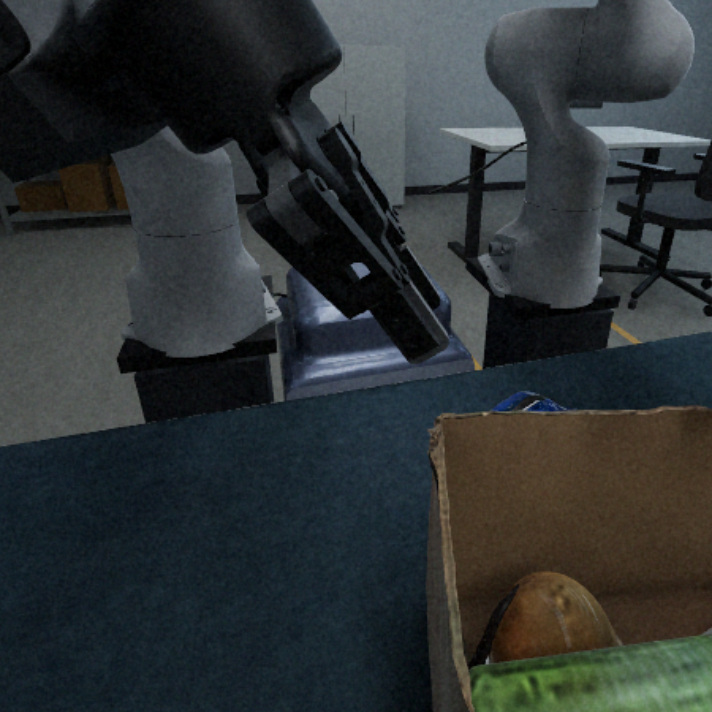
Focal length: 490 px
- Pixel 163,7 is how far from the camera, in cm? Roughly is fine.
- 15cm
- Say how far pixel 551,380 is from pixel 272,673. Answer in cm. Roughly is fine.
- 38cm
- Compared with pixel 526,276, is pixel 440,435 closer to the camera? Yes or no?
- yes
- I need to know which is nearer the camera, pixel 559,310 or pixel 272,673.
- pixel 272,673
